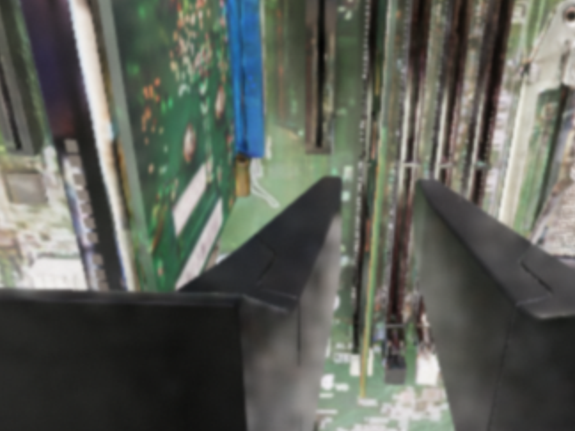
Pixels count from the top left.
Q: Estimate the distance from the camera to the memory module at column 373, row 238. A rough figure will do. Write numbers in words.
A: five inches
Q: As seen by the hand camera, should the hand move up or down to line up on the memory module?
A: down
